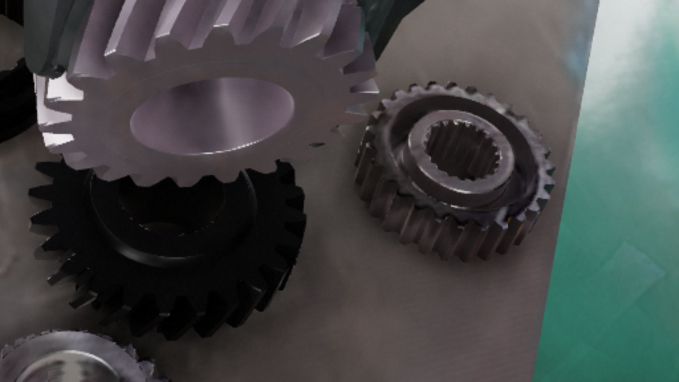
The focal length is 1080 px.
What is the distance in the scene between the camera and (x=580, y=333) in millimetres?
1232

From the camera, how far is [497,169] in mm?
314

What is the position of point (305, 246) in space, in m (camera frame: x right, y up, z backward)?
(-0.010, -0.016, -0.305)

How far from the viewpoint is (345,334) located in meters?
0.288

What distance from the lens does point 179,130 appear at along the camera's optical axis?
202mm

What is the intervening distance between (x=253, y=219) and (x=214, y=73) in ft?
0.326

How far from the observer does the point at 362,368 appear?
11.14 inches

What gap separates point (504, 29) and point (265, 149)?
0.198 m

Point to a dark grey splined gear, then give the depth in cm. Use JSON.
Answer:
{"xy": [475, 145], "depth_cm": 32.8}

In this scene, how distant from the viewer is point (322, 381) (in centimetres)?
27.8

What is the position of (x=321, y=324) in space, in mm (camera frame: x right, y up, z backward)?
(-5, -36, -289)

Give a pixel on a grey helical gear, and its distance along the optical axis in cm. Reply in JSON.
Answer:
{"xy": [211, 27], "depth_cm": 16.4}

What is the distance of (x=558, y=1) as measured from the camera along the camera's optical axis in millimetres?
399

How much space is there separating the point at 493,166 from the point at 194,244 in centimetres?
10.1

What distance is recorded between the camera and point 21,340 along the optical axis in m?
0.248
